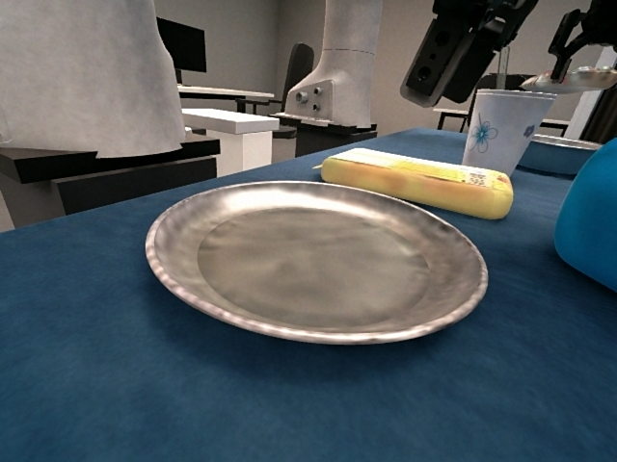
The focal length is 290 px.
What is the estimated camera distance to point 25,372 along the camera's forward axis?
2.84 inches

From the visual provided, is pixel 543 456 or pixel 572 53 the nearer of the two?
pixel 543 456

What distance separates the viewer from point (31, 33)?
0.193 metres

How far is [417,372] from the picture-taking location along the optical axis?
0.082 meters

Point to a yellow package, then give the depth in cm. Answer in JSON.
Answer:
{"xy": [417, 177], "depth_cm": 21.3}

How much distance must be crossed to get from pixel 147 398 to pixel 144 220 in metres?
0.107

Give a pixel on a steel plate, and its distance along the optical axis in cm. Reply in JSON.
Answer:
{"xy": [389, 277], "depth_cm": 12.2}

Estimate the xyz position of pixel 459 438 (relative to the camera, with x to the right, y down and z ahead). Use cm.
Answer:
(3.4, 4.7, 6.7)

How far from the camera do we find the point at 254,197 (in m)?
0.179

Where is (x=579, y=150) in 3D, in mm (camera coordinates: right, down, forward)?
(325, -96, 350)

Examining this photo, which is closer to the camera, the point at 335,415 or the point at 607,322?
the point at 335,415

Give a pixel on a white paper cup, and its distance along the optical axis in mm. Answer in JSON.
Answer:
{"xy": [504, 129], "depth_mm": 300}

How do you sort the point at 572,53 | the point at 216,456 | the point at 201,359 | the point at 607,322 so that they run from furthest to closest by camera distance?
the point at 572,53
the point at 607,322
the point at 201,359
the point at 216,456

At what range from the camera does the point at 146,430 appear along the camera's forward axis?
0.063m

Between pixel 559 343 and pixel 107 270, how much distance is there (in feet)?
0.535

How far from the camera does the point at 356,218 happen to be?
17.8cm

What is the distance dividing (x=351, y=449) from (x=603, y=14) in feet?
2.367

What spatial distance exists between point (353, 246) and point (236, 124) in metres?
0.379

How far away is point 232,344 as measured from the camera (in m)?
0.086

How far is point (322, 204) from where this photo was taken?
0.188 meters
